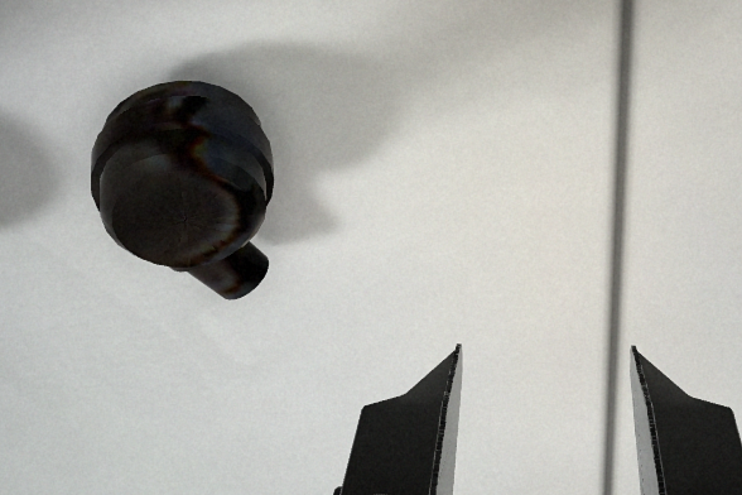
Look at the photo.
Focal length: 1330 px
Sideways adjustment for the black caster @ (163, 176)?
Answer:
About 3.3 inches to the left.
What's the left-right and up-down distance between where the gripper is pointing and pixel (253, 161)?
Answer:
Shift 2.6 inches to the left and 0.1 inches up.
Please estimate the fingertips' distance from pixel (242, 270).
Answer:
About 5.5 inches from pixel (242, 270).
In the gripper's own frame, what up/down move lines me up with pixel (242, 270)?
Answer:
The TCP, moving up or down in the gripper's own frame to center on pixel (242, 270), needs to go 1.3 inches down.
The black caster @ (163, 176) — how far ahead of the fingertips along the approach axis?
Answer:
Roughly 3.2 inches ahead of the tips.
